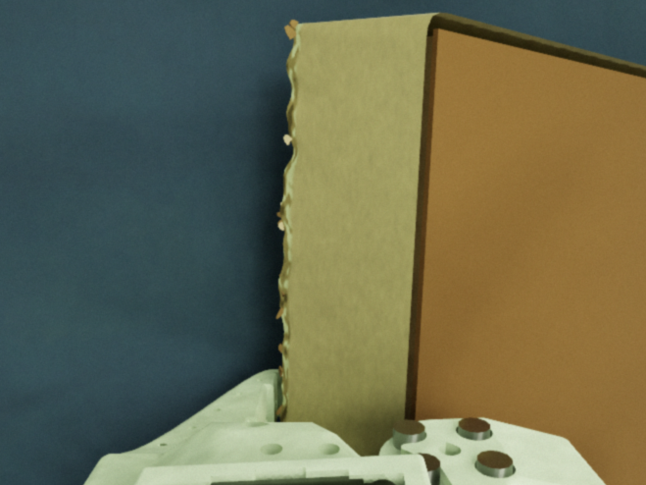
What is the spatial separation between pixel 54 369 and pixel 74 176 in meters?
0.045

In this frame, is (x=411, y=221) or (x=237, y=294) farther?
(x=237, y=294)

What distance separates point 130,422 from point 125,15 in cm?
9.9

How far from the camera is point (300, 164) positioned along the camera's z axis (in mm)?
146

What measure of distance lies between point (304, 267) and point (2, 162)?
2.70 inches

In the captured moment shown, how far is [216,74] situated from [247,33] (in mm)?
14

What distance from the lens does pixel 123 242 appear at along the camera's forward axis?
16.1 cm

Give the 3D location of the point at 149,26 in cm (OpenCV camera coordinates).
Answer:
(-4.1, -5.1, 15.7)

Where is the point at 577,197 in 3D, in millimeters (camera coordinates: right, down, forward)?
(63, -11, 165)

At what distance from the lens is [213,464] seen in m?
0.071

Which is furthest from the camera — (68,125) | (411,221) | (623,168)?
(623,168)

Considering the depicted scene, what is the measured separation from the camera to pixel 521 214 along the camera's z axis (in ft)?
0.490

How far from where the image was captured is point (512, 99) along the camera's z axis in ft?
0.463

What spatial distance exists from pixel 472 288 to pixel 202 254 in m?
0.071

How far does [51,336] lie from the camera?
0.508 feet

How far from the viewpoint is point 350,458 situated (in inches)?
2.80

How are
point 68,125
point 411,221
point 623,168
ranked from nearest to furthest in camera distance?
point 411,221 < point 68,125 < point 623,168

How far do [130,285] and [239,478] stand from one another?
103 millimetres

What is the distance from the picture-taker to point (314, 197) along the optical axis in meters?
0.143

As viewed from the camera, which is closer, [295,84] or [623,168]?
[295,84]

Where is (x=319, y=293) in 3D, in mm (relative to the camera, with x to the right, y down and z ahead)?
(-1, 11, 145)

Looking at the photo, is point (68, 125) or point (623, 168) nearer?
point (68, 125)

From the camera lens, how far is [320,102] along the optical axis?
0.460 feet
